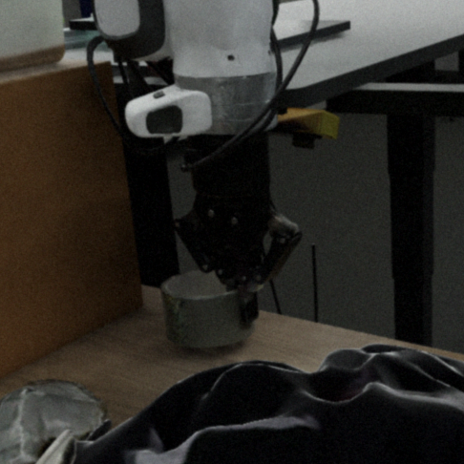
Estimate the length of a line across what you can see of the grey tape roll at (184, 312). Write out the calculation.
Real size ≈ 7.6 cm
Opposite edges: (163, 313), (239, 304)
Apparent size = sqrt((239 - 163)^2 + (313 - 304)^2) = 77 px
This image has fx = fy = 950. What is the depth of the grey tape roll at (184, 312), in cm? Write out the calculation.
Depth = focal length * real size / apparent size = 950 * 7.6 / 77 = 93.8 cm
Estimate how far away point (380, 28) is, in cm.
152.9
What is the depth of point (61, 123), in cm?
89.5
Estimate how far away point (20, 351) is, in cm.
90.3
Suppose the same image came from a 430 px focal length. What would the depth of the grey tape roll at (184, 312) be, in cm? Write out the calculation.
Depth = focal length * real size / apparent size = 430 * 7.6 / 77 = 42.4 cm
